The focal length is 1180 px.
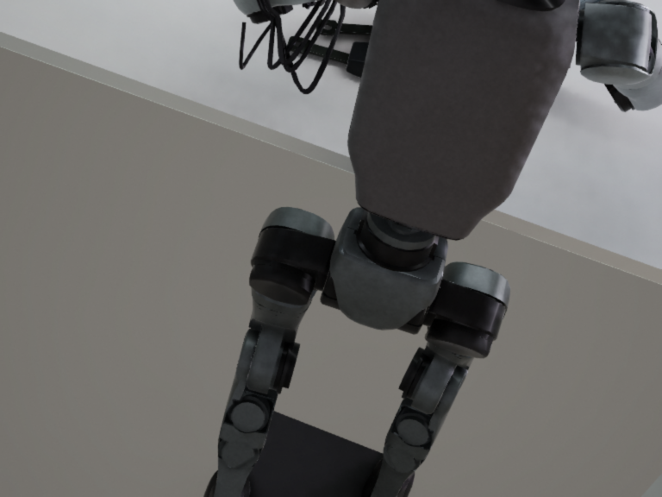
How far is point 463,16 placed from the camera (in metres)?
1.180

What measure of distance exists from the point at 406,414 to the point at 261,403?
224 mm

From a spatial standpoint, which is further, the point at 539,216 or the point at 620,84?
the point at 539,216

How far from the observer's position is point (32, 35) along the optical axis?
149.5cm

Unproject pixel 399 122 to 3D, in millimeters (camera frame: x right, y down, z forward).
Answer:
(73, -133, 1254)

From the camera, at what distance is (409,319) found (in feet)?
4.669

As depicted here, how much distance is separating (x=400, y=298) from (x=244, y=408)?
454 mm

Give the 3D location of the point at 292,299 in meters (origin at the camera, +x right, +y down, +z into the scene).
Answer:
(-0.048, 0.065, 1.492)

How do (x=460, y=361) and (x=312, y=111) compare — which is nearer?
(x=312, y=111)

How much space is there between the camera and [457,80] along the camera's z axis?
121.1 cm

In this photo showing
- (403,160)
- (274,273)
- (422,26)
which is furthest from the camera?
(274,273)

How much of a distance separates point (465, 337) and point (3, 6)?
0.723 m

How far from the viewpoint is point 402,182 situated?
1293 mm

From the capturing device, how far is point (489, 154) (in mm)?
1250

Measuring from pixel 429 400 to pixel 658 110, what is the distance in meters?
0.530

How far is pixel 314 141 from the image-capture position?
4.881 ft

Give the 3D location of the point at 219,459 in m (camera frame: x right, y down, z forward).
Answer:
(-0.170, 0.321, 1.805)

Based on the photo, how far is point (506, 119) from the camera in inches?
48.20

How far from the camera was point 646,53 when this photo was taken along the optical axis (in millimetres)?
1220

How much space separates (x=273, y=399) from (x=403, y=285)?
453 millimetres

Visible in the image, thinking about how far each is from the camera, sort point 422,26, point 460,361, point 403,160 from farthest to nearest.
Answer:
point 460,361 > point 403,160 > point 422,26

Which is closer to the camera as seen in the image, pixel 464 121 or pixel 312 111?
pixel 464 121

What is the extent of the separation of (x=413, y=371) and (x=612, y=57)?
2.227 feet
